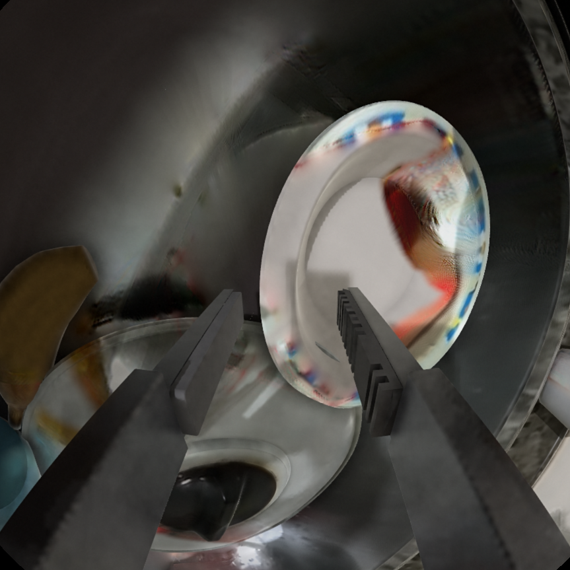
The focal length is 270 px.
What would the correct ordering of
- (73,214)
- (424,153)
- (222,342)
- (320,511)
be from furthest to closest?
(320,511) → (424,153) → (73,214) → (222,342)

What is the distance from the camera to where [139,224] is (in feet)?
0.35

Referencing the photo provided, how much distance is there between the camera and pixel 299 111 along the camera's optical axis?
0.414 ft

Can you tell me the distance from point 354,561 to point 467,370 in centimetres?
19.9

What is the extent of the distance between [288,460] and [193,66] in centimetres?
22.4

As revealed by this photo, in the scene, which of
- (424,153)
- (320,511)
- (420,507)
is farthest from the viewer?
(320,511)

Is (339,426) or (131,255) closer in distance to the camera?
(131,255)

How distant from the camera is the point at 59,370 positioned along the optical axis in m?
0.08

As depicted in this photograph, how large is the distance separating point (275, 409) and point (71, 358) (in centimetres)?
9.8

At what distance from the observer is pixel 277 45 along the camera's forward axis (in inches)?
4.17

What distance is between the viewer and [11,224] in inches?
2.90

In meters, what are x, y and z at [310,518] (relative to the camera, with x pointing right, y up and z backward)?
(0.024, -0.233, -0.201)

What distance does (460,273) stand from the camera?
16.3 cm

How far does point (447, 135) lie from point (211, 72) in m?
0.12

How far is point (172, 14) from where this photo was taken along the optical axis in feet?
0.25

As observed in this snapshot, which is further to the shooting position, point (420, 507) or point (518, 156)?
point (518, 156)

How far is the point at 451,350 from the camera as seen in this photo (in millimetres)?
180

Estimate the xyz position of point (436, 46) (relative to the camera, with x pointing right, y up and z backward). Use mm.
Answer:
(71, 112, -78)

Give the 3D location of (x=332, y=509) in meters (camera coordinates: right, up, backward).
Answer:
(0.043, -0.211, -0.192)

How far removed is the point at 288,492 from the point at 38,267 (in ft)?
0.66

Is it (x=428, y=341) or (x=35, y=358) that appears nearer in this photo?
(x=35, y=358)

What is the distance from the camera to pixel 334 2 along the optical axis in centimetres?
7.7

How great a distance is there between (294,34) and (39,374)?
20.3 cm
